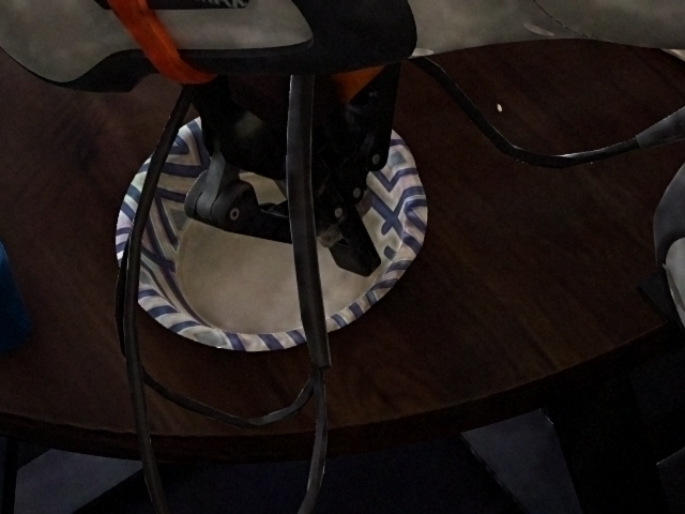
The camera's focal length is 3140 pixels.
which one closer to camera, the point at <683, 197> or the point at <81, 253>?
the point at <683, 197>

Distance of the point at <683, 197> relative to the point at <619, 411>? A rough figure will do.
0.9 meters

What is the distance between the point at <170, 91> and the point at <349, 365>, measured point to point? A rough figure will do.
0.2 meters

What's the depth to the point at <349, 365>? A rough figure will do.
1.5 meters

